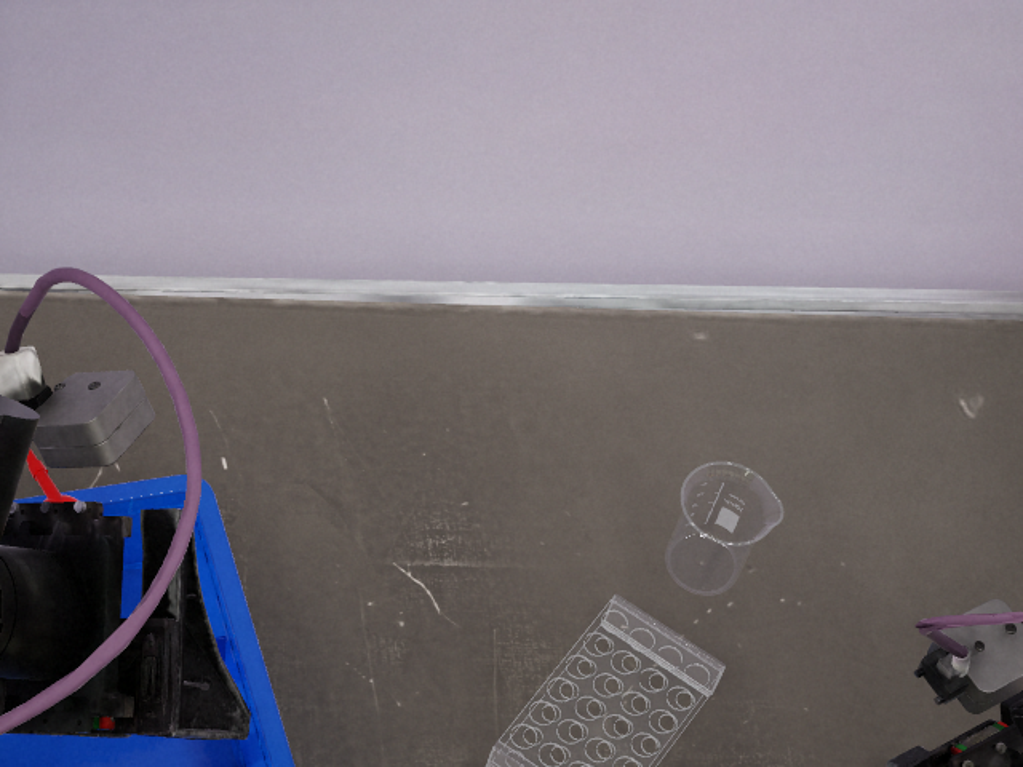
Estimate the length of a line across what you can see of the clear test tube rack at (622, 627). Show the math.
Actual span ≈ 8.1 cm
Edges: (552, 672), (661, 760)
Span in pixels = sqrt((661 - 552)^2 + (760 - 672)^2) = 140 px
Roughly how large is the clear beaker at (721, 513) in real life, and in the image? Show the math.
Actual span ≈ 8.2 cm
Edges: (673, 579), (754, 471)
Span in pixels = sqrt((754 - 673)^2 + (579 - 471)^2) = 135 px
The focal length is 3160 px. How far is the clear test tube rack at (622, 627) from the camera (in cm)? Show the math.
Depth = focal length * actual span / span in pixels = 3160 * 8.1 / 140 = 182.8 cm
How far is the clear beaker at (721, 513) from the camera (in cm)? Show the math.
Depth = focal length * actual span / span in pixels = 3160 * 8.2 / 135 = 191.9 cm
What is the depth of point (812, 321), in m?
1.989
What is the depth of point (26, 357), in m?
1.398
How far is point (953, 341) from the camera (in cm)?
200.1
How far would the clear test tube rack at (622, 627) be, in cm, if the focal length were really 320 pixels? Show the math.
Depth = focal length * actual span / span in pixels = 320 * 8.1 / 140 = 18.5 cm
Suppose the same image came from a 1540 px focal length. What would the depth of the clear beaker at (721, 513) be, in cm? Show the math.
Depth = focal length * actual span / span in pixels = 1540 * 8.2 / 135 = 93.5 cm
